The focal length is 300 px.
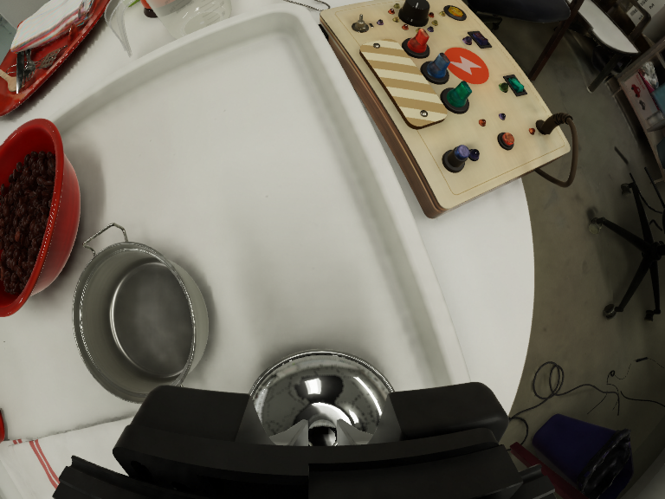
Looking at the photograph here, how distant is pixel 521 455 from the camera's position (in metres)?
0.775

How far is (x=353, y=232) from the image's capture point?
0.197m

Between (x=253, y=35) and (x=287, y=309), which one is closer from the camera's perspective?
(x=287, y=309)

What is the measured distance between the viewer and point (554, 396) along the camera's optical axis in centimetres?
89.3

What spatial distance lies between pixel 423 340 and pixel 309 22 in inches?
9.87

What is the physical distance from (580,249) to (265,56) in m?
1.353

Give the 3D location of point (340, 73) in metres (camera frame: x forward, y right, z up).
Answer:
(0.184, 0.006, 0.122)

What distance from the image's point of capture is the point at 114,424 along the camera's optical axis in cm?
15.9

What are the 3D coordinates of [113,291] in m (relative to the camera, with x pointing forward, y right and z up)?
(0.181, -0.162, -0.031)

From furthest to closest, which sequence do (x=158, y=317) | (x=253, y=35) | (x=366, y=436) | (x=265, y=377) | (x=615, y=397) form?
(x=615, y=397), (x=253, y=35), (x=158, y=317), (x=265, y=377), (x=366, y=436)

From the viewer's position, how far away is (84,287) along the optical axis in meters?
0.152

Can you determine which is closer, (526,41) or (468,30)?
(468,30)

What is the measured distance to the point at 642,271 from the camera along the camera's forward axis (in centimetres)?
84.5

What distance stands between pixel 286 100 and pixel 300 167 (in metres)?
0.060

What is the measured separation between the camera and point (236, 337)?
185 millimetres

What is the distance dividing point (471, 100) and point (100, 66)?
1.220 ft

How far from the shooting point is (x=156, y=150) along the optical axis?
203 mm
